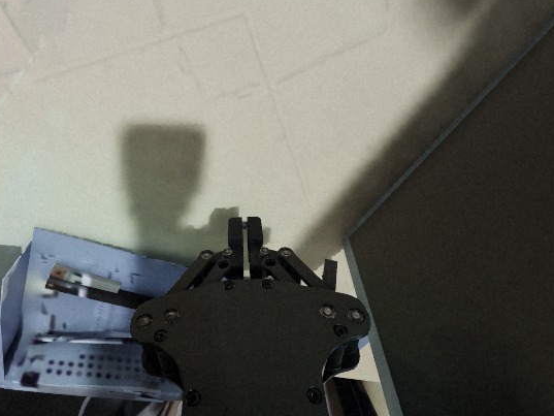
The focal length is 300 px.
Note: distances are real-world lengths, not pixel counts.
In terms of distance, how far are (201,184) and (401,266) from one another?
0.130m

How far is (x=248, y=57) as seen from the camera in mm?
153

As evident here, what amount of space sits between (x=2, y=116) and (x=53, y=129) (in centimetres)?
2.4

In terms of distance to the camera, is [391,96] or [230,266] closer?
[230,266]

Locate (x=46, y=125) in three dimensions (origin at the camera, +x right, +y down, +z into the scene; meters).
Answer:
(-0.125, -0.045, 0.145)

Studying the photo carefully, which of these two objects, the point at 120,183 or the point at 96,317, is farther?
the point at 96,317

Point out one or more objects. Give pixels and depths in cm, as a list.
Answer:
- thin black strip (93, 282): 21.0 cm

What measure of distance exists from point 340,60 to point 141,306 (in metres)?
0.159

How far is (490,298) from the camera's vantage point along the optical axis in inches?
5.40

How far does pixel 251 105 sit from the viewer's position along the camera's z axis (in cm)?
17.1

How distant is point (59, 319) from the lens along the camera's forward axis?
236mm

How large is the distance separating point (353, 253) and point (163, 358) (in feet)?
0.527

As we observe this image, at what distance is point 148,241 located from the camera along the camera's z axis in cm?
21.4

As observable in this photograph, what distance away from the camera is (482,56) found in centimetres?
19.2

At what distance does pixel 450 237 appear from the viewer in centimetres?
17.0

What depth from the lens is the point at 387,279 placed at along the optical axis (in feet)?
0.634

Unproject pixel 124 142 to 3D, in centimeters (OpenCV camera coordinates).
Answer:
(-9.0, -3.8, 16.3)

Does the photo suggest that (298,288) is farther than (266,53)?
No
